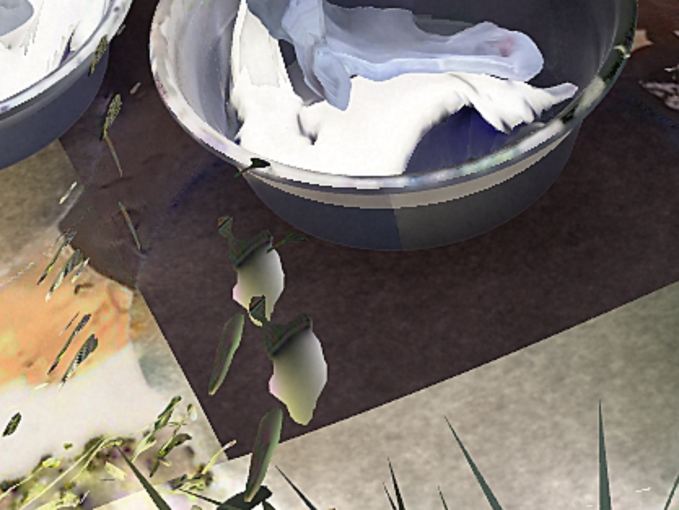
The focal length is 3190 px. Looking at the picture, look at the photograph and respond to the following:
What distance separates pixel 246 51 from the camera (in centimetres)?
382.6

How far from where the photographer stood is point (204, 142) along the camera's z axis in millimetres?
3585

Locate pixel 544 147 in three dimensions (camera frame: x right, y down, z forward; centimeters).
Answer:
(22.7, -11.9, 352.5)

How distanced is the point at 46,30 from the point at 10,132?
16.0 cm

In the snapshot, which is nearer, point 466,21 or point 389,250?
point 389,250

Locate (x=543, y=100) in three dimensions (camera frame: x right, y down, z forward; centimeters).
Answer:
(23.9, -18.2, 375.2)

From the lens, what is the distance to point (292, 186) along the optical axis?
360.0 cm

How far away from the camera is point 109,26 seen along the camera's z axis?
382.5 centimetres

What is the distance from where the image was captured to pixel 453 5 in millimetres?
3940

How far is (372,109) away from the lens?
12.299 ft

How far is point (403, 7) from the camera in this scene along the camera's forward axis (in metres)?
3.954

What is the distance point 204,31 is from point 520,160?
0.488m

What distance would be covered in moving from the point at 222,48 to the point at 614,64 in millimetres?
516

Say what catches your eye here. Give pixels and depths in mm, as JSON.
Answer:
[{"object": "crumpled cloth", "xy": [332, 28], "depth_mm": 3803}]

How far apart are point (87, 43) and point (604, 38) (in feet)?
2.033

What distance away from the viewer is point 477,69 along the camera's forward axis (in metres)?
3.732
